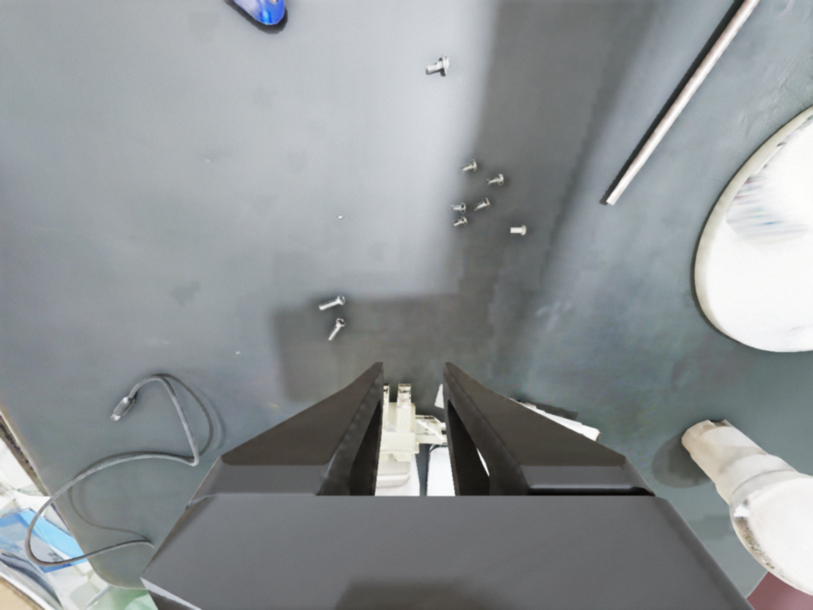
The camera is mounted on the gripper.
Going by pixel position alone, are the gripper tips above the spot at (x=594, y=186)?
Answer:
no
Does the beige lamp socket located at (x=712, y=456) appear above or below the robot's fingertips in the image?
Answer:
below
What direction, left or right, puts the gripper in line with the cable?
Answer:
left
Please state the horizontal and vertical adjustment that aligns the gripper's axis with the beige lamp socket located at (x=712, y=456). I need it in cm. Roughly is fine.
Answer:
20 centimeters right, 10 centimeters down
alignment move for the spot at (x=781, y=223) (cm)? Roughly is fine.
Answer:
18 centimeters right, 5 centimeters up
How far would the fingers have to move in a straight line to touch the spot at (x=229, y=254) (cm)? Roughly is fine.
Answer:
approx. 13 centimeters
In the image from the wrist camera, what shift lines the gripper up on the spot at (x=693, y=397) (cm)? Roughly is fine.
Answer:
19 centimeters right, 7 centimeters down
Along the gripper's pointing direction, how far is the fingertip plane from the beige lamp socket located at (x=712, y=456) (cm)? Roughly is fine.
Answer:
approx. 5 centimeters
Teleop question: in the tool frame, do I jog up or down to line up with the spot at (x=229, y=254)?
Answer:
up
